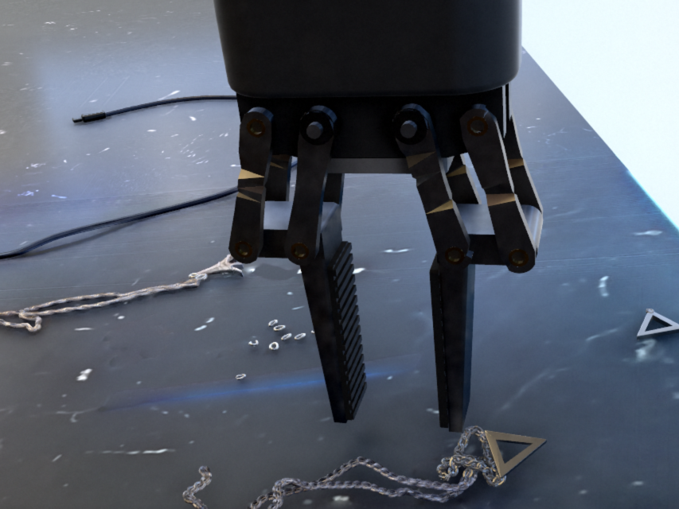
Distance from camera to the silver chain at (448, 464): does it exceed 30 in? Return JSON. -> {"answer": false}
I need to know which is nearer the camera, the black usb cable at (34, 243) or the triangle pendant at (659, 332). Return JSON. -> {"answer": "triangle pendant"}
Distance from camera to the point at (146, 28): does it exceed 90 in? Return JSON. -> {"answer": false}
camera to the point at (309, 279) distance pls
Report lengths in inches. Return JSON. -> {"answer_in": 12}
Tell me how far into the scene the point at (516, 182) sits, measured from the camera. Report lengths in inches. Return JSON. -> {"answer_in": 12}
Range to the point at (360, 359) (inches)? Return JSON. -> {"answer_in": 13}
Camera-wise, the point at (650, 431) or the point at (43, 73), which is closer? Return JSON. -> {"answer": "point at (650, 431)"}
